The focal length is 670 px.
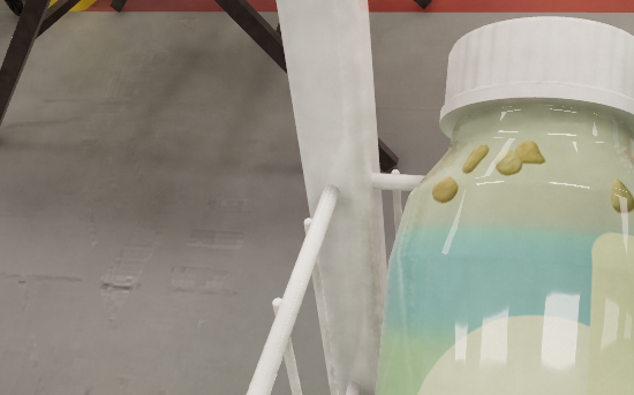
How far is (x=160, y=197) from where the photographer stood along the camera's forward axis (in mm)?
945

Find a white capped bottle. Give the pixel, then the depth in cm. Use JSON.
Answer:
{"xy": [506, 285], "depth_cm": 10.2}

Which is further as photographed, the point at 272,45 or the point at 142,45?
the point at 142,45

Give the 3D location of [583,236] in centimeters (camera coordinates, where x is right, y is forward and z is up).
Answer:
(4.1, 10.1, -0.6)

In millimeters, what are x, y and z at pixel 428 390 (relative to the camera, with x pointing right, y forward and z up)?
(18, 106, -30)

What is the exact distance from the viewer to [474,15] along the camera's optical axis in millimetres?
1278

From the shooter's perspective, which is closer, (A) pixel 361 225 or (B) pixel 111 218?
(A) pixel 361 225

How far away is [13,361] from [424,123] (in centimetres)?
62.2

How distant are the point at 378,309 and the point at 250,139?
865 millimetres

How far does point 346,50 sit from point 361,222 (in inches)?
1.79

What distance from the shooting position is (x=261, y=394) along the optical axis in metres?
0.113

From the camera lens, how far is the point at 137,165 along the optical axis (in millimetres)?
1013

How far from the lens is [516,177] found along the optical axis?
0.352ft

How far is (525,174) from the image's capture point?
107 millimetres

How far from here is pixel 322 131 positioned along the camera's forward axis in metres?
0.146

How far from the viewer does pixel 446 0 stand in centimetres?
134.4

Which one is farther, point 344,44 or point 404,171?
point 404,171

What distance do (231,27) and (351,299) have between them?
1.248m
